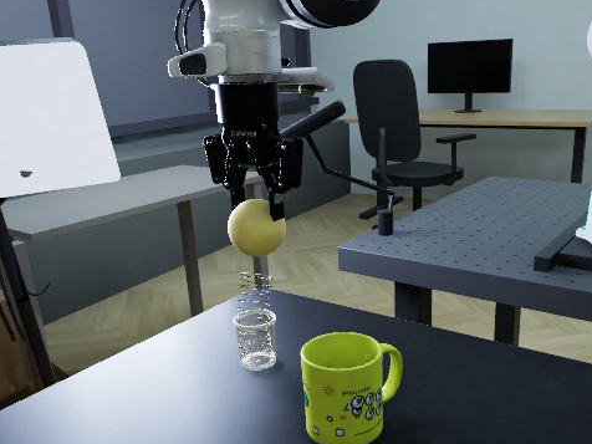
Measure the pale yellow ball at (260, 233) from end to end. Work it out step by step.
Real size ≈ 7.2 cm
Endpoints: (235, 207), (275, 248)
Size in the image = √((275 - 235)² + (248 - 207)²) = 57 px
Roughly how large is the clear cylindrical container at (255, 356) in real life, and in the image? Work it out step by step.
Real size ≈ 8.3 cm
Endpoints: (254, 309), (254, 370)
Size in the image = 370 - 309 = 61 px
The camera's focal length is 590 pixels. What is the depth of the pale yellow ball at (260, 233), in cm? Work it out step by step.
Distance = focal length × real size / size in the image = 590 × 7.2 / 57 = 74.5 cm
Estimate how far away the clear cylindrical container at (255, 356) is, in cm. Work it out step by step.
Distance = focal length × real size / size in the image = 590 × 8.3 / 61 = 80.3 cm
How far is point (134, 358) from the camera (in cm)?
82.3
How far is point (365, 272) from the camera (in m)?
1.14
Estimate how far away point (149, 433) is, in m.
0.65
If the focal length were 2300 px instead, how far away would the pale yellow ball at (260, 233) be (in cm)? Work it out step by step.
Distance = focal length × real size / size in the image = 2300 × 7.2 / 57 = 290.5 cm
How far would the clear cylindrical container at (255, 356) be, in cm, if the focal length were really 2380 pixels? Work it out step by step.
Distance = focal length × real size / size in the image = 2380 × 8.3 / 61 = 323.8 cm
